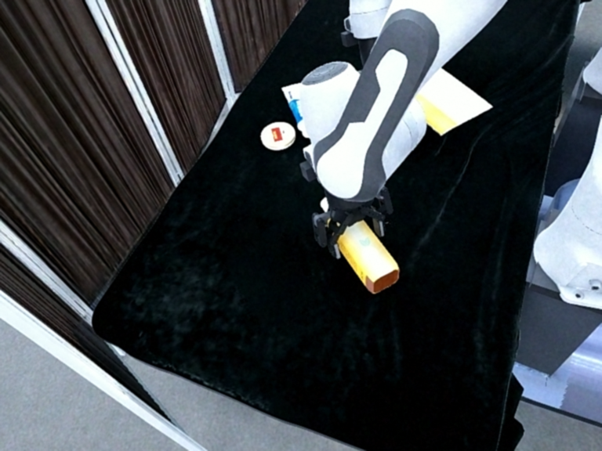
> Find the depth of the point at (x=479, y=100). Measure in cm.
110.3
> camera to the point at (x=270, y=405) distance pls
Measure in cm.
76.7
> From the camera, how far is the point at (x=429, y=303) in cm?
83.7
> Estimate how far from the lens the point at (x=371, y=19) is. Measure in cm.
89.9
